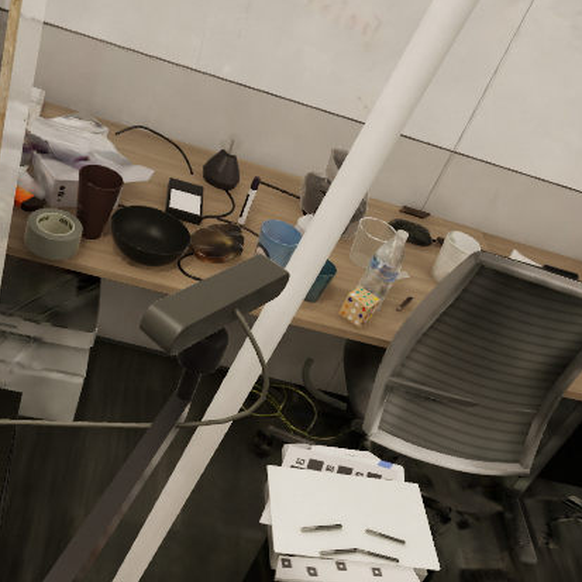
Looking at the spot at pixel (182, 59) and the spot at pixel (522, 369), the camera sits closer to the spot at pixel (522, 369).
The distance from the camera to the spot at pixel (455, 240) is 2.16 metres.
The Euclidean distance from the spot at pixel (182, 59) to the spot at pixel (522, 369) measures 1.09 metres.
The depth of the spot at pixel (95, 217) is 1.74 metres.
The distance from the camera to the spot at pixel (193, 474) comes out to 1.06 metres.
A string stretched from the spot at pixel (455, 240) to the spot at pixel (95, 217) would measure 0.90 metres.
The depth of the spot at pixel (276, 4) is 2.09 metres.
In the real scene, the spot at pixel (276, 4) and the spot at pixel (79, 161) are separated by 0.61 metres, point to point.
